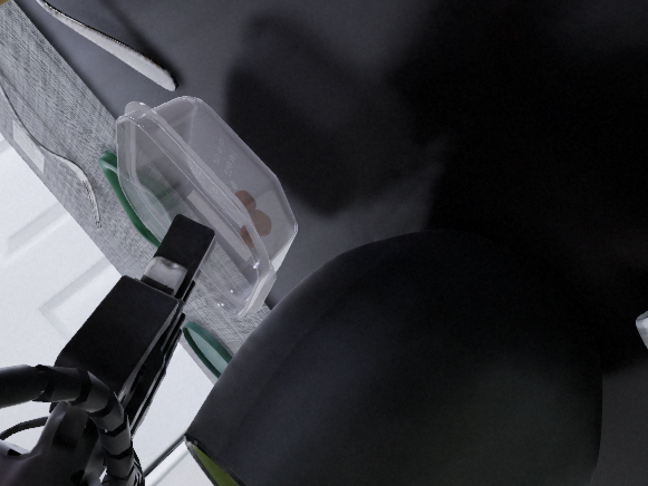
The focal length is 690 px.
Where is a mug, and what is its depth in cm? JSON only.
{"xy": [378, 462], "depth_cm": 16.9}
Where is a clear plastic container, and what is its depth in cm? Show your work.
Pixel: (218, 178)
Edge pixels: (126, 106), (276, 275)
Apparent size = sqrt((276 - 126)**2 + (275 - 106)**2) = 226 px
True size ~ 9.2 cm
Depth = focal length * true size / apparent size = 690 * 9.2 / 226 = 28.1 cm
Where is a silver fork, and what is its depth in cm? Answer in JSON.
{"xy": [89, 193], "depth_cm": 57.1}
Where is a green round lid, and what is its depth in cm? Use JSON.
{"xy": [218, 359], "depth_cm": 63.5}
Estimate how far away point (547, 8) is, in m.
0.153
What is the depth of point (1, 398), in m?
0.174
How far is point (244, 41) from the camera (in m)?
0.256
